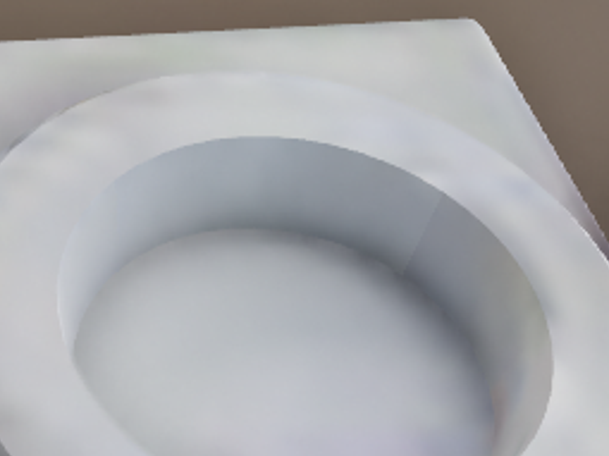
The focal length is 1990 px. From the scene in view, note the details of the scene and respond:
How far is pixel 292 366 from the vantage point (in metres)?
0.29

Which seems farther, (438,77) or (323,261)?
(438,77)

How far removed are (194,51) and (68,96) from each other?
0.03 meters

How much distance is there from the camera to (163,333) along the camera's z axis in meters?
0.29

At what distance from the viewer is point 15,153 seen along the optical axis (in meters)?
0.29

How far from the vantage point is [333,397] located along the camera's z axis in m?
0.29

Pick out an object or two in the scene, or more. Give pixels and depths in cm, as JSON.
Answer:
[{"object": "white round holder", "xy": [125, 333], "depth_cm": 28.8}]

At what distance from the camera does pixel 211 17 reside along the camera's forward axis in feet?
1.20

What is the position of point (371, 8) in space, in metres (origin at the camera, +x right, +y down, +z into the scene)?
(0.013, -0.042, 0.379)

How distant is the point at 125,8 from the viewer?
1.191 ft

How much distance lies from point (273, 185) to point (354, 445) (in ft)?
0.15

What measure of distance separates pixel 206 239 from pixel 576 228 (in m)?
0.06

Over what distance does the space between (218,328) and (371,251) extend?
0.03 metres

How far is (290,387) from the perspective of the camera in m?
0.29

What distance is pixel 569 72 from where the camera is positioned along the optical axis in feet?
1.24

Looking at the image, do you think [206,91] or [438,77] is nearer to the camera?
[206,91]

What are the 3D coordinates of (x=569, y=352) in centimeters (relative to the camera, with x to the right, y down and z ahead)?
(3.8, 1.8, 28.3)

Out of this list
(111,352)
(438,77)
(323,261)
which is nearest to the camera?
(111,352)
